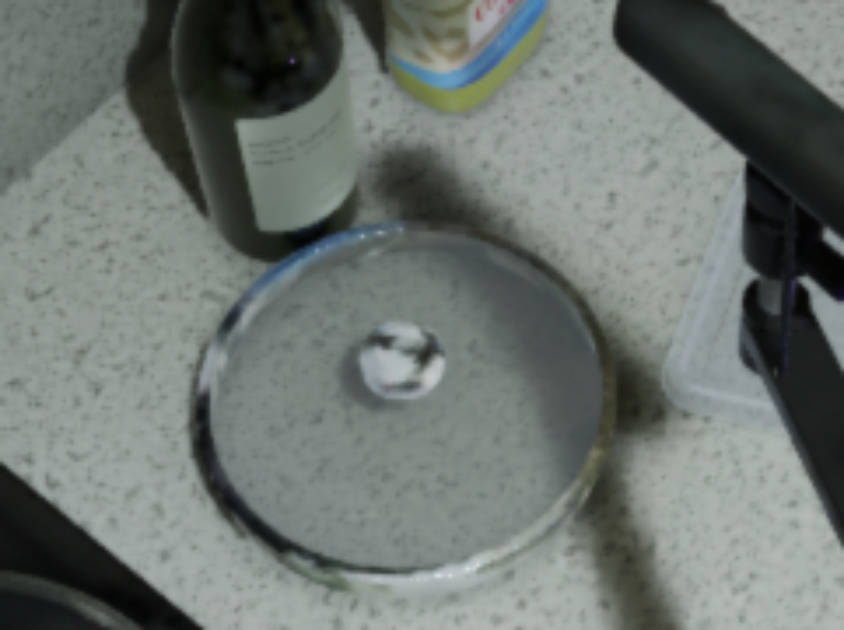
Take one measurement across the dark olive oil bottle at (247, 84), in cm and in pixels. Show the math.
Actual size ≈ 9.1 cm
Edge pixels: (179, 101), (346, 60)
Size in the image = sqrt((346 - 179)^2 + (101 - 60)^2) = 172 px
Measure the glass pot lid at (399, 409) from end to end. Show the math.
Actual size ≈ 22.5 cm
Edge pixels: (196, 409), (615, 409)
Size in the image = 615 - 196 = 419 px
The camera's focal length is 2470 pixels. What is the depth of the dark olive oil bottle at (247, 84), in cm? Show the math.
Distance = focal length * actual size / size in the image = 2470 * 9.1 / 172 = 130.7 cm
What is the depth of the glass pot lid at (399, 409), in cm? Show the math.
Distance = focal length * actual size / size in the image = 2470 * 22.5 / 419 = 132.6 cm
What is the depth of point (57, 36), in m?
1.403
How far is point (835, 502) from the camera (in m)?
0.871
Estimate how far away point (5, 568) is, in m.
1.258
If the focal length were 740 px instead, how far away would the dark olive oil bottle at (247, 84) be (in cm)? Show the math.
Distance = focal length * actual size / size in the image = 740 * 9.1 / 172 = 39.2 cm
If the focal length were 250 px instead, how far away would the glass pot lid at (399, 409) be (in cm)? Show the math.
Distance = focal length * actual size / size in the image = 250 * 22.5 / 419 = 13.4 cm
